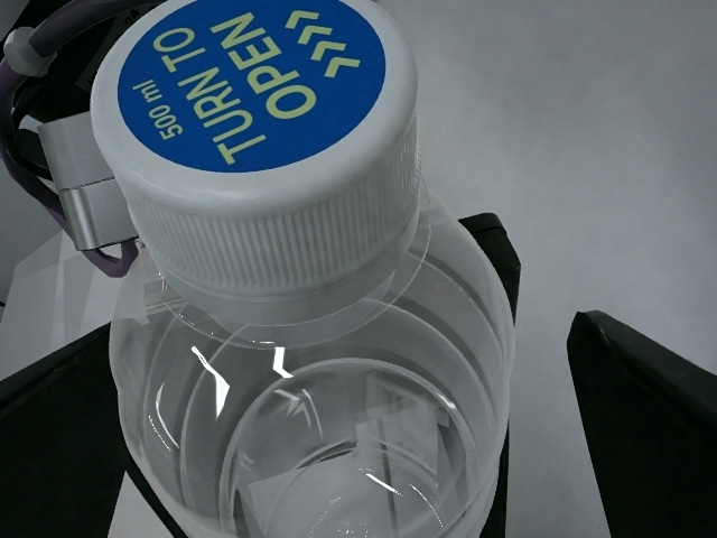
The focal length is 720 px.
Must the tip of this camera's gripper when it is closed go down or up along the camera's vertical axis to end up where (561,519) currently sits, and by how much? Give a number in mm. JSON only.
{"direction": "down", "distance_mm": 141}

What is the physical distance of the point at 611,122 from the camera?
502 millimetres

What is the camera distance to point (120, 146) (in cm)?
6.0

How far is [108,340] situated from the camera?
0.426 ft

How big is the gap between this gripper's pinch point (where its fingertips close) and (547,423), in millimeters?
345

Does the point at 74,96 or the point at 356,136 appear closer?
the point at 356,136

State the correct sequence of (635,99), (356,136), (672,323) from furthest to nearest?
1. (635,99)
2. (672,323)
3. (356,136)

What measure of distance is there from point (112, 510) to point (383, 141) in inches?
4.08

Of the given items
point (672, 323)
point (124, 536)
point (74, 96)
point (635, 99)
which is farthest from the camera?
point (124, 536)

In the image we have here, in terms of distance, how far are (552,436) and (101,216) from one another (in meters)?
0.381

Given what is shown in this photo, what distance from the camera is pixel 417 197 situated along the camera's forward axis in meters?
0.074

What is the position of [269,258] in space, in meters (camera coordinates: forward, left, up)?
(0.063, 0.008, 0.001)

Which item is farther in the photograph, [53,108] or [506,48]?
[506,48]

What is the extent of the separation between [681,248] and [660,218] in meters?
0.026

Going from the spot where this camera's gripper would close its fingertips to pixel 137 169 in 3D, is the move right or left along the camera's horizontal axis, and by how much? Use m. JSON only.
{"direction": "left", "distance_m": 0.017}

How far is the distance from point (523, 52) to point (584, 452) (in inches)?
12.59

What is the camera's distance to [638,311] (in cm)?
44.1

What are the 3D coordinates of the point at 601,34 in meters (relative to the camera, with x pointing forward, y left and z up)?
(0.535, -0.181, 0.175)

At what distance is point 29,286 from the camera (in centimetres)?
99.3

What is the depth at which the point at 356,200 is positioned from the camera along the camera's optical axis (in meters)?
0.061

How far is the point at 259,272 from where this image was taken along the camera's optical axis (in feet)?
0.212

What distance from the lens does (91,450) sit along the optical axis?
0.403ft

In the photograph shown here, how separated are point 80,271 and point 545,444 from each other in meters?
0.671

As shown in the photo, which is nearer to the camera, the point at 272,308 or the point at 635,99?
the point at 272,308

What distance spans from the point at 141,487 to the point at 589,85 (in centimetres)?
45.4

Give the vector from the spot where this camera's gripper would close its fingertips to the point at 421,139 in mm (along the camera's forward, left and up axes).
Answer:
(474, -55, 117)

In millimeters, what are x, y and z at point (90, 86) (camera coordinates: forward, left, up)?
(199, 74, 51)
